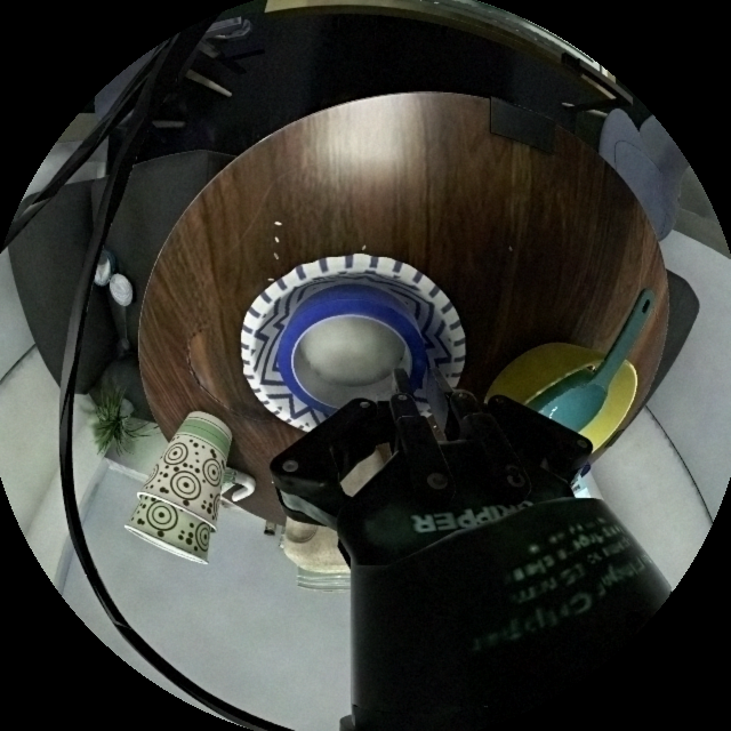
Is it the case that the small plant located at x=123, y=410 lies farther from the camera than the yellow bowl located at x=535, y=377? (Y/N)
Y

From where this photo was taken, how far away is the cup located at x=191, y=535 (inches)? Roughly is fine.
roughly 6 inches

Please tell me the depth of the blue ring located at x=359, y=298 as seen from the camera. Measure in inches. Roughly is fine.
roughly 6 inches

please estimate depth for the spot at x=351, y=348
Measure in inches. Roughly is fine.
roughly 8 inches

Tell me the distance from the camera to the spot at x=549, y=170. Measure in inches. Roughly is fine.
roughly 4 inches

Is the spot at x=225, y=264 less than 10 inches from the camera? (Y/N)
Y

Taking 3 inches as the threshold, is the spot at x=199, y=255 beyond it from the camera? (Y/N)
Y

